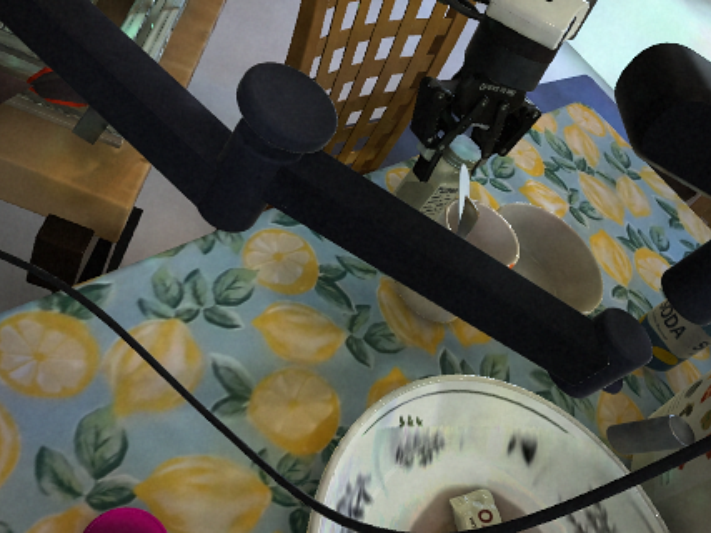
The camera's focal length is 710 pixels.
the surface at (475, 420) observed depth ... 23.6 inches
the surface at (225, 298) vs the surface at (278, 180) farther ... the surface at (225, 298)
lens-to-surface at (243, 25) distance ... 85.6 inches
